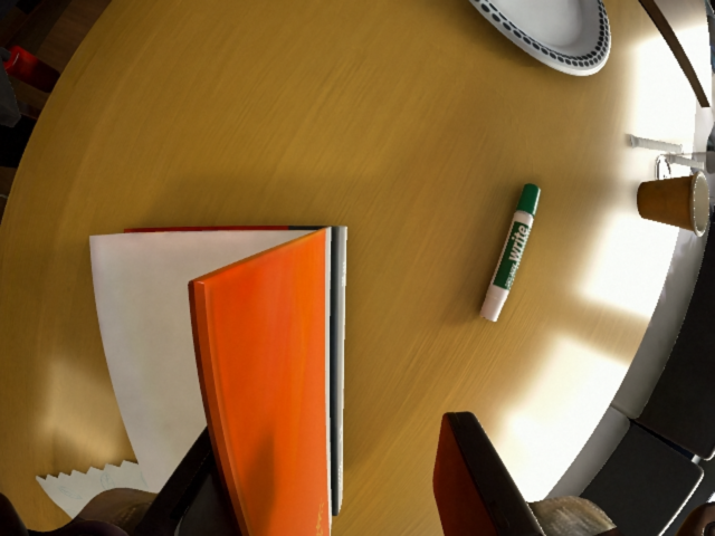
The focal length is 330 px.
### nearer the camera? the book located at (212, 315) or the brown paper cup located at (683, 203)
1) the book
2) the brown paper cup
1

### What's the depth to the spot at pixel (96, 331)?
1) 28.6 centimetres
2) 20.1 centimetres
2

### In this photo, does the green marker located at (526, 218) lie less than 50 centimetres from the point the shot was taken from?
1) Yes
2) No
1

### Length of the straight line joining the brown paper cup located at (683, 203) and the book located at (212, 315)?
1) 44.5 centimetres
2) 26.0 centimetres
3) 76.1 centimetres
1

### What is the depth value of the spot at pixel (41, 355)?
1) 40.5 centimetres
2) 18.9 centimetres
2

